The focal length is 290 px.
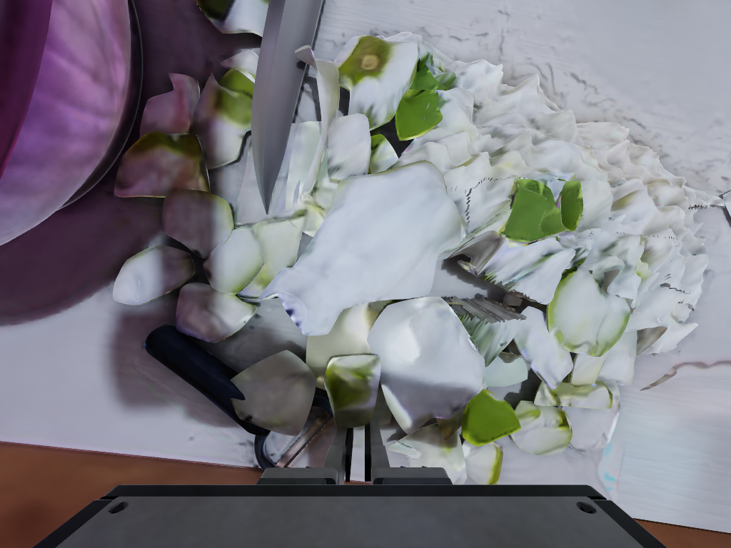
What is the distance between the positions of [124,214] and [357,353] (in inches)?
6.85

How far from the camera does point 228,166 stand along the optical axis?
0.604 feet

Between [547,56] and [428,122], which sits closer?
[428,122]

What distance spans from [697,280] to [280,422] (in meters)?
0.257

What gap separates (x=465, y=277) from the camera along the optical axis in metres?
0.191

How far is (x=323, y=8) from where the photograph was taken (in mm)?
171

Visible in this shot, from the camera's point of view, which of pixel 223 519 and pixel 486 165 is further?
pixel 486 165

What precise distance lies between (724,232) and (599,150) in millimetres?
108

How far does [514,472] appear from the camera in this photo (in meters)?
0.208

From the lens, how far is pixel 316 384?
17.5 cm

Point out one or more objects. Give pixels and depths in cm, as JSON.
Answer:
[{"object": "peel", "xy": [383, 67], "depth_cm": 14.5}, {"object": "knife", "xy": [266, 138], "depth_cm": 17.0}]

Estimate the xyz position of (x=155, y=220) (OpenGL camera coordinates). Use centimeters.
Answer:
(-13.6, 3.5, -18.9)

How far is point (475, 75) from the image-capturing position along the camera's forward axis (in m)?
0.161

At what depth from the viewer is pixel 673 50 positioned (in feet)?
0.560

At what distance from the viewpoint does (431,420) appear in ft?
0.670

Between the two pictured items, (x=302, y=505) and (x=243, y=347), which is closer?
(x=302, y=505)

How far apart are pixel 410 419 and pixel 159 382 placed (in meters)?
0.173

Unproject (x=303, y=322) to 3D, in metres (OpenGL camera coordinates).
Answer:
(-0.030, -0.023, -0.142)
